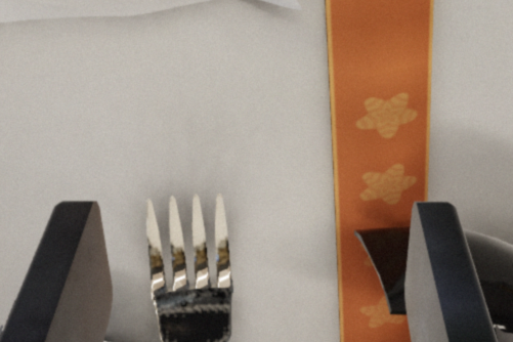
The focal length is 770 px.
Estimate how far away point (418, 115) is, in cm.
21.2
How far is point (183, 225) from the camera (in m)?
0.224
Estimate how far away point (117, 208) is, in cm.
21.8
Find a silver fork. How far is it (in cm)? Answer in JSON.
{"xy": [201, 340], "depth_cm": 23.9}
